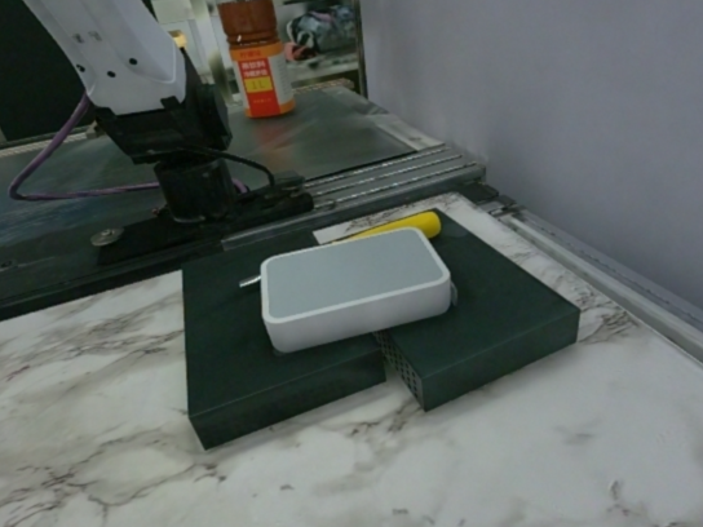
the small white network switch at (387, 296) distance to camera (centimeters): 25.0
viewer distance to the dark network switch at (228, 341) (centimeters): 27.5
pixel (151, 399) distance from viewpoint (centimeters): 28.4
depth of pixel (556, 258) (centimeters): 36.7
